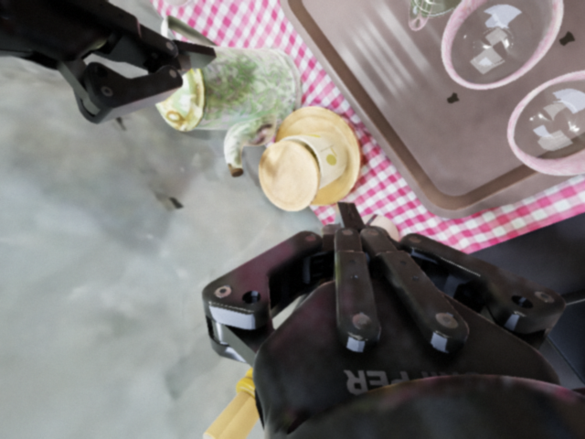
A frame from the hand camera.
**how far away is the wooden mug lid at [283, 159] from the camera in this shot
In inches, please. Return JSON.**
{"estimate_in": 14.1}

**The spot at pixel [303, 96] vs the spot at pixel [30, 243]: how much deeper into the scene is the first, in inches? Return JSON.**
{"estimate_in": 7.7}

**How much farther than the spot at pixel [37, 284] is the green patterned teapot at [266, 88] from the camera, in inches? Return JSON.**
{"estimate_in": 5.9}

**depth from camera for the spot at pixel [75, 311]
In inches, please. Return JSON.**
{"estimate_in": 8.9}

